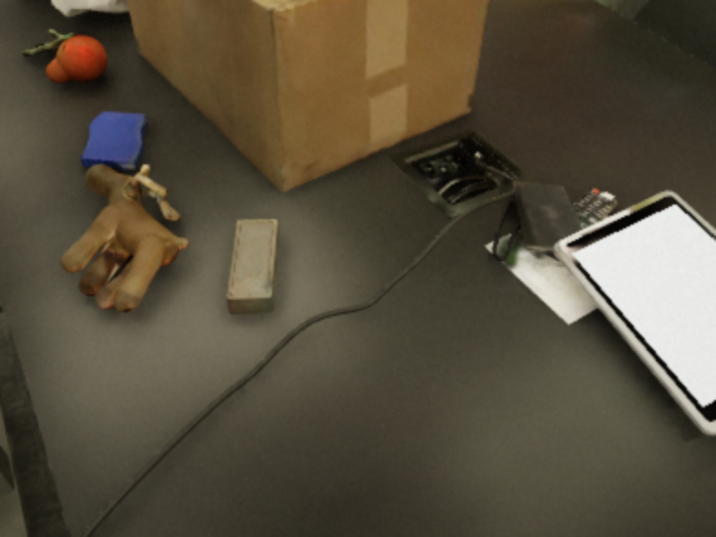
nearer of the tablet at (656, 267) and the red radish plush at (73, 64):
the tablet
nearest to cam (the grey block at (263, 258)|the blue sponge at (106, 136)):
the grey block
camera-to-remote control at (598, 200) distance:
884 millimeters
